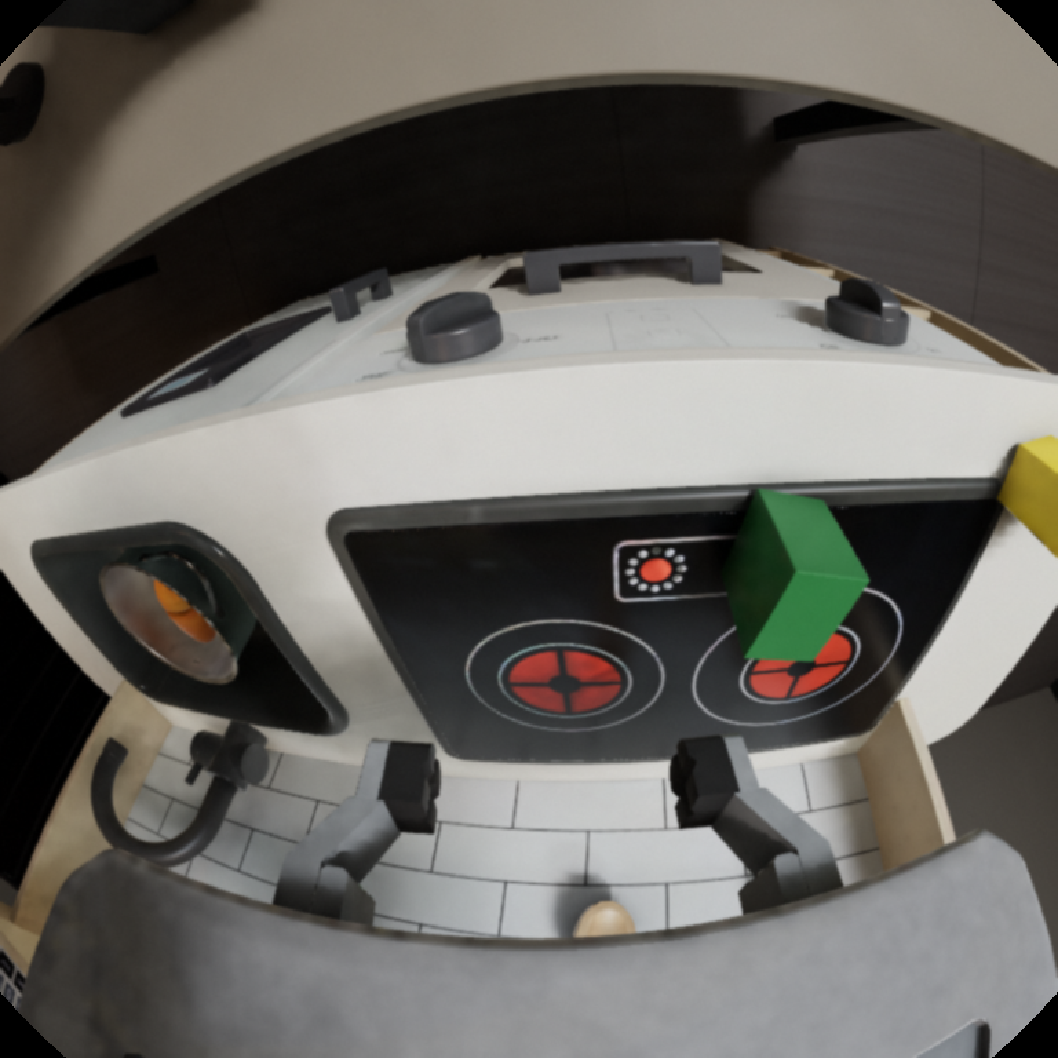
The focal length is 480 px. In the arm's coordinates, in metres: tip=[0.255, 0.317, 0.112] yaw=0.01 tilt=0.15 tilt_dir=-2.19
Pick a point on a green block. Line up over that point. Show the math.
Green block: at (799, 554)
Going straight down, the gripper lands at: (568, 553)
Offset right in the picture ≈ 0.062 m
Offset up in the picture ≈ 0.030 m
Picture right, in the arm's axes = (cos(yaw), sin(yaw)) = (cos(0.01), sin(0.01)) = (1.000, 0.010)
Picture up, in the arm's axes = (-sin(yaw), cos(yaw)) = (-0.010, 1.000)
Move = offset right × picture right + offset up × picture up = 0.062 × (1.000, 0.010) + 0.030 × (-0.010, 1.000) = (0.062, 0.031) m
New position = tip + move = (0.255, 0.317) + (0.062, 0.031) = (0.317, 0.348) m
Distance to move = √(0.062² + 0.031²) = 0.069 m
Lined up to begin with (within 0.02 m)? 0.069 ≥ 0.02, so no
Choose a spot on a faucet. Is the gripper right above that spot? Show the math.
Faucet: at (101, 806)
Going straight down, the gripper lands at: (568, 553)
Offset right in the picture ≈ -0.323 m
Offset up in the picture ≈ -0.189 m
Picture right, in the arm's axes = (cos(yaw), sin(yaw)) = (cos(0.01), sin(0.01)) = (1.000, 0.010)
Picture up, in the arm's axes = (-sin(yaw), cos(yaw)) = (-0.010, 1.000)
Move = offset right × picture right + offset up × picture up = -0.323 × (1.000, 0.010) + (-0.189) × (-0.010, 1.000) = (-0.321, -0.192) m
New position = tip + move = (0.255, 0.317) + (-0.321, -0.192) = (-0.066, 0.125) m
Distance to move = √((-0.321)² + (-0.192)²) = 0.374 m
Lined up (within 0.02 m)? 0.374 ≥ 0.02, so no
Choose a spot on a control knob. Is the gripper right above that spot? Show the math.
Control knob: at (448, 318)
Going straight down, the gripper lands at: (568, 553)
Offset right in the picture ≈ -0.050 m
Offset up in the picture ≈ 0.064 m
Picture right, in the arm's axes = (cos(yaw), sin(yaw)) = (cos(0.01), sin(0.01)) = (1.000, 0.010)
Picture up, in the arm's axes = (-sin(yaw), cos(yaw)) = (-0.010, 1.000)
Move = offset right × picture right + offset up × picture up = -0.050 × (1.000, 0.010) + 0.064 × (-0.010, 1.000) = (-0.051, 0.064) m
New position = tip + move = (0.255, 0.317) + (-0.051, 0.064) = (0.204, 0.381) m
Distance to move = √((-0.051)² + 0.064²) = 0.082 m
Lined up (within 0.02 m)? 0.082 ≥ 0.02, so no
